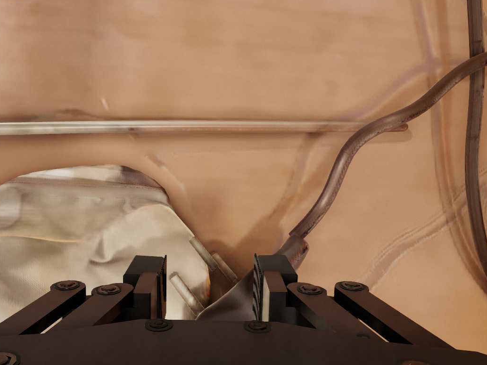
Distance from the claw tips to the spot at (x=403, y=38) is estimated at 19.1 centimetres.
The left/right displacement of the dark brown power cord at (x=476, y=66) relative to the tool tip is 11.6 centimetres right.
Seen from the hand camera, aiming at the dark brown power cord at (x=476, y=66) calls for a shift up.
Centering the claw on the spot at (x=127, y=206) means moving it 3.9 centimetres left and 0.2 centimetres up.
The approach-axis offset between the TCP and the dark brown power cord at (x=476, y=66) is 8.7 centimetres.
